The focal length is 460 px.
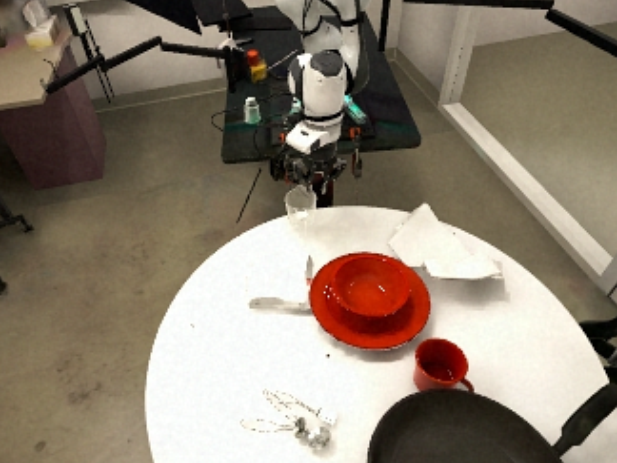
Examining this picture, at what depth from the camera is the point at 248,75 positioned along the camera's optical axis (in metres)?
1.698

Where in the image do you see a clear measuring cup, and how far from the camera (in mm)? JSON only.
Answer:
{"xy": [299, 202], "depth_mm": 1251}

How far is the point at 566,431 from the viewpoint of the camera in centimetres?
80.4

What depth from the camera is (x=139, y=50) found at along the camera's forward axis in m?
1.511

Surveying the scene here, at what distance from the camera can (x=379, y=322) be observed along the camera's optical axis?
39.90 inches

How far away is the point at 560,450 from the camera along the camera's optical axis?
79.7cm

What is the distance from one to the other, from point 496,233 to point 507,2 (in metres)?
1.135

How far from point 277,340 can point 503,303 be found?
0.507 meters

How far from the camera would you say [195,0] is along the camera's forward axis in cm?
202.2

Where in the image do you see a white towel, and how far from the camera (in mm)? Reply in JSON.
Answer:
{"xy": [435, 241], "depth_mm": 1155}

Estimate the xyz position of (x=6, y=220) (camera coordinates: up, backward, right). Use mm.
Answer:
(57, -2162, -1541)

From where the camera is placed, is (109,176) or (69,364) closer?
(69,364)

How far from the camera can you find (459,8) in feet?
8.321

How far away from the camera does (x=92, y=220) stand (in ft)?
7.609

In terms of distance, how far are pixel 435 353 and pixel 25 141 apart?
2.319m

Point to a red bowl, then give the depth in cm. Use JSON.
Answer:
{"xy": [381, 296], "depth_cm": 105.7}

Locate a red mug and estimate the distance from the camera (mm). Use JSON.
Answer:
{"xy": [440, 362], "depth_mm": 959}

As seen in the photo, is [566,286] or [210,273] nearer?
[210,273]

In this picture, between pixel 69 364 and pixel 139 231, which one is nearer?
pixel 69 364

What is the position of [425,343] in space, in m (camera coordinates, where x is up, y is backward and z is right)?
(-0.215, -0.908, 0.219)

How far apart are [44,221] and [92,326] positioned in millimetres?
812
